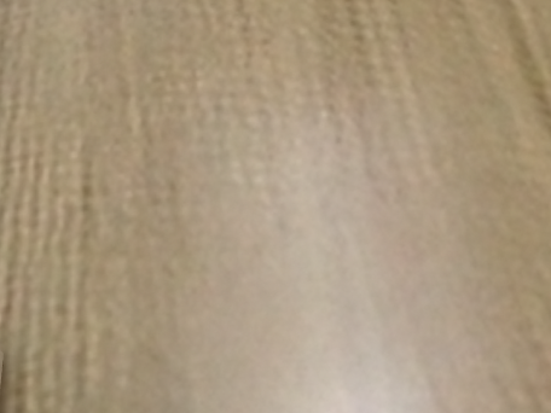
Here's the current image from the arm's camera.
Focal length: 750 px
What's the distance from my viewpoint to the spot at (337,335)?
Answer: around 142 mm
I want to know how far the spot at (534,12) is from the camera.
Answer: around 177 mm
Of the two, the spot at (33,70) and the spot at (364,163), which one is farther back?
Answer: the spot at (33,70)
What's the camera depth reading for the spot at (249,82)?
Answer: around 176 mm
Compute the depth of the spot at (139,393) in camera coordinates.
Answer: around 141 mm
